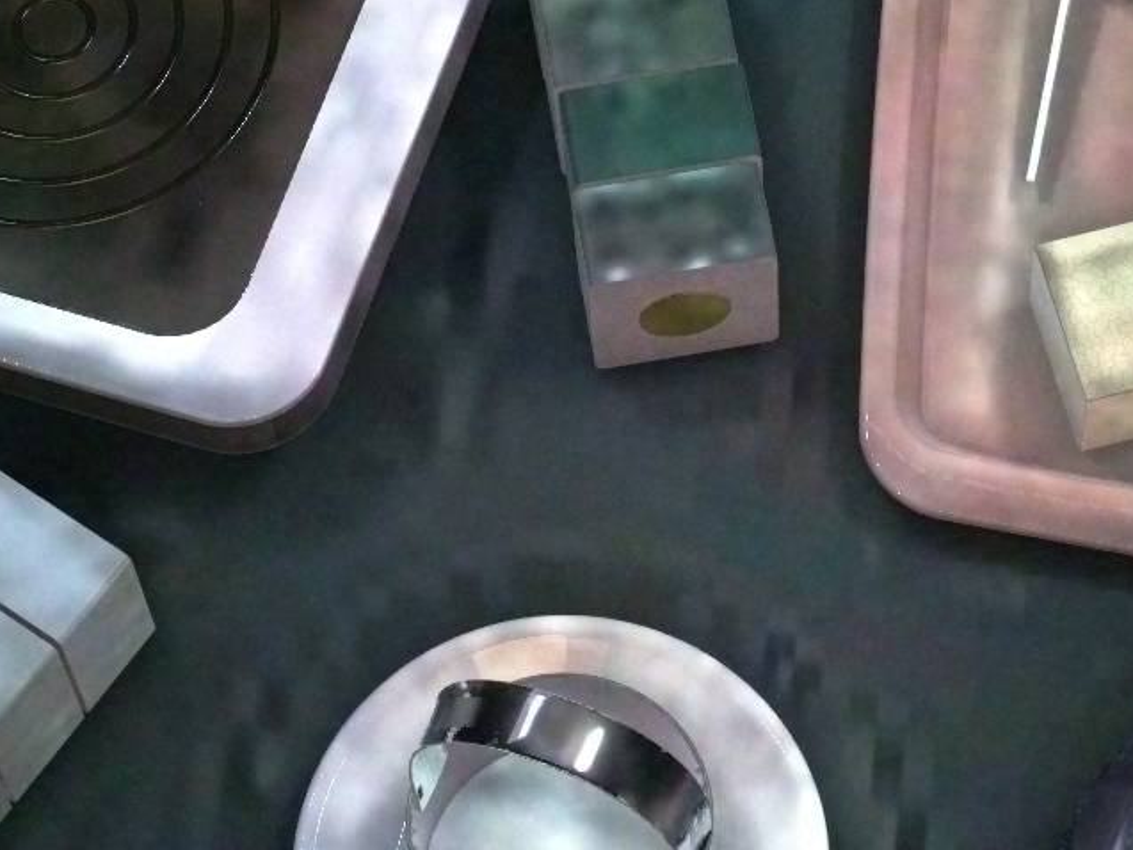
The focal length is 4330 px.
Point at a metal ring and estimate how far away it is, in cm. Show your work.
Location: (658, 767)
Endpoints: (409, 761), (702, 761)
Apparent size = 702 - 409 = 293 px
Real size ≈ 5.5 cm
Distance = focal length * real size / apparent size = 4330 * 5.5 / 293 = 81.3 cm
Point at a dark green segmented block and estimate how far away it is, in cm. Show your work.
Location: (635, 32)
Endpoints: (546, 85), (736, 50)
Apparent size = sqrt((736 - 546)^2 + (85 - 50)^2) = 193 px
Real size ≈ 3.8 cm
Distance = focal length * real size / apparent size = 4330 * 3.8 / 193 = 85.3 cm
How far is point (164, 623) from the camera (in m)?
0.836
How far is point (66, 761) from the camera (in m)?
0.824
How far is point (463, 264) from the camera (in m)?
0.868
